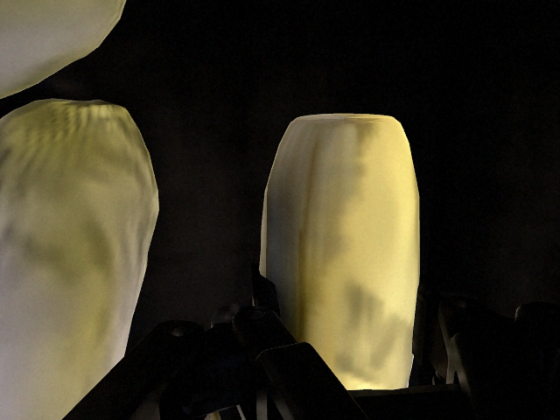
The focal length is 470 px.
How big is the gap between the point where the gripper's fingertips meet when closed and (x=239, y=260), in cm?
4.7

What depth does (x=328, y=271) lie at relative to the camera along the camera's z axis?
127 mm

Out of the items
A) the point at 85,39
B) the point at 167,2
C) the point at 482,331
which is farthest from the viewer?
the point at 167,2

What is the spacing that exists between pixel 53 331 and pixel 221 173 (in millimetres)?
88

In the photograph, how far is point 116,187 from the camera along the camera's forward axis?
0.135m

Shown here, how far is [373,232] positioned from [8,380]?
0.338ft

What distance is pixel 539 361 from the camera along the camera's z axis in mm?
119

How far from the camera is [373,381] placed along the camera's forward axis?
135 mm

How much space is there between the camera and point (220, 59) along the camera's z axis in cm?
18.1

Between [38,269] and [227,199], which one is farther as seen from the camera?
[227,199]

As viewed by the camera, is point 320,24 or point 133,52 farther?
point 320,24

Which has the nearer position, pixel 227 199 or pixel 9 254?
pixel 9 254

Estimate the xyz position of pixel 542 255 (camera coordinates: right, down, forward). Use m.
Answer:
(0.097, 0.017, 0.175)

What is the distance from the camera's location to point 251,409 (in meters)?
0.121

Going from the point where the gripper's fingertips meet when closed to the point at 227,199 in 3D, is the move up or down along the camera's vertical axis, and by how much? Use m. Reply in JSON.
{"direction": "up", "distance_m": 0.031}

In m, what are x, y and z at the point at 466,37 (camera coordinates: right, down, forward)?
(0.079, -0.073, 0.200)

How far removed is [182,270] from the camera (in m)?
0.195

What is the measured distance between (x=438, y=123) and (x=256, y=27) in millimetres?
97

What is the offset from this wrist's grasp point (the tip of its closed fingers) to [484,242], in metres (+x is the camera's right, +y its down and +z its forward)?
(0.070, -0.013, 0.030)

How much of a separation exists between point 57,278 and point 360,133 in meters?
0.088

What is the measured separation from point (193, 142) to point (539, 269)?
0.458ft

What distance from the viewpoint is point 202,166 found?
0.617ft

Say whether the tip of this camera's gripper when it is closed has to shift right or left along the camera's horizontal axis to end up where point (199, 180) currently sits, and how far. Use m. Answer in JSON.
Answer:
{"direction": "left", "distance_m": 0.050}

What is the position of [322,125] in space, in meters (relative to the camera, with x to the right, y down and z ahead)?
(0.011, -0.023, 0.127)

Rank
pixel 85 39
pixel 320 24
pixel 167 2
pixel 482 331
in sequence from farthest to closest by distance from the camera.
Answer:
pixel 320 24
pixel 167 2
pixel 85 39
pixel 482 331

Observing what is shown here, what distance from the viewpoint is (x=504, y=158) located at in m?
0.187

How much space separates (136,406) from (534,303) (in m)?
0.102
